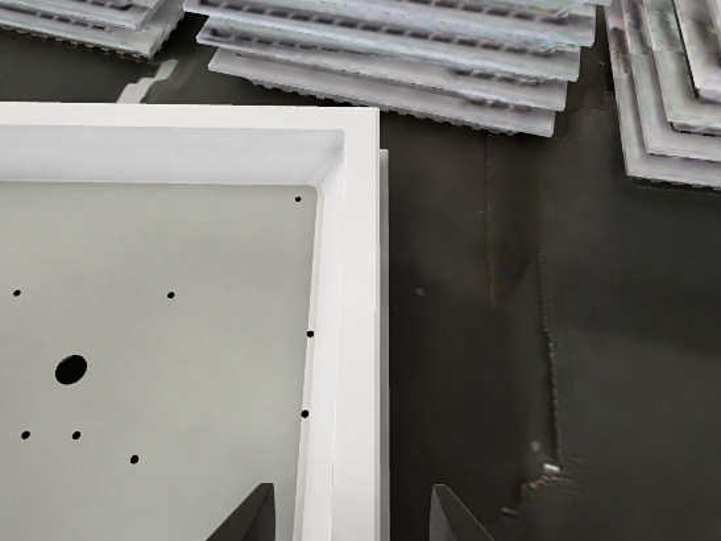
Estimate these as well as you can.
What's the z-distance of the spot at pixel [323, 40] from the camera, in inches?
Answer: 9.9 inches
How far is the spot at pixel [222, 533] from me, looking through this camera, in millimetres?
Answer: 79 millimetres
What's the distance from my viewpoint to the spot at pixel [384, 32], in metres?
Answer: 0.231 metres
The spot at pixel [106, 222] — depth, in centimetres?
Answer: 17.9 centimetres
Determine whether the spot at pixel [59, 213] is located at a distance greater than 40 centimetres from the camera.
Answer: no
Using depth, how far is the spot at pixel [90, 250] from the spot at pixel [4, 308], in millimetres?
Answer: 33 millimetres
